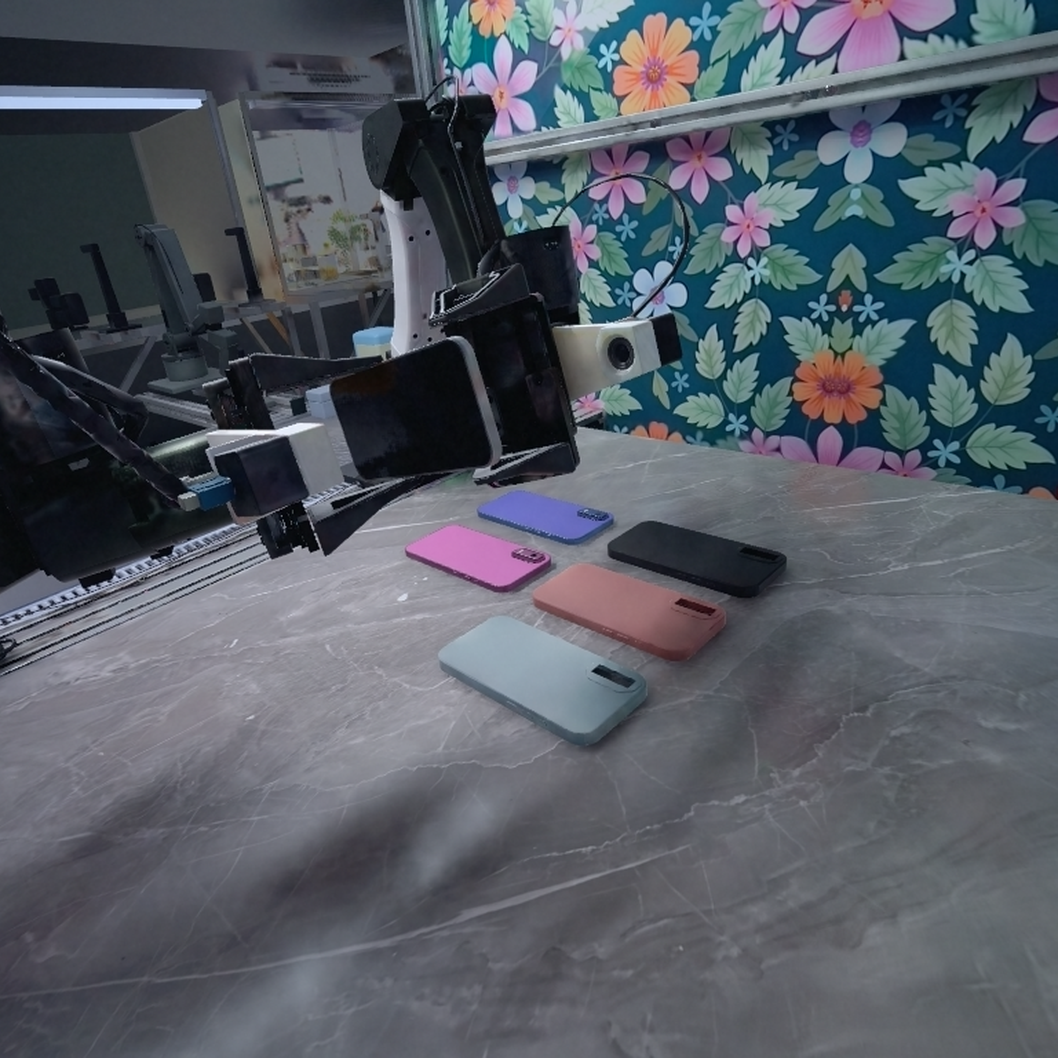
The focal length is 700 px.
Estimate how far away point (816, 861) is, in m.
0.348
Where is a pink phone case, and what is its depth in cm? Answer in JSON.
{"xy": [633, 613], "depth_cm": 55.1}
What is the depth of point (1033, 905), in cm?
31.7
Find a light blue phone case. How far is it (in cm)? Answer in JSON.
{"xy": [477, 657], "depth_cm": 52.0}
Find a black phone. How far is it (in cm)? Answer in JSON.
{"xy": [420, 394], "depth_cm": 40.2}
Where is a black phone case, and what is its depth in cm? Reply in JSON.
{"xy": [697, 558], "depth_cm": 61.9}
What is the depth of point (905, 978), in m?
0.294
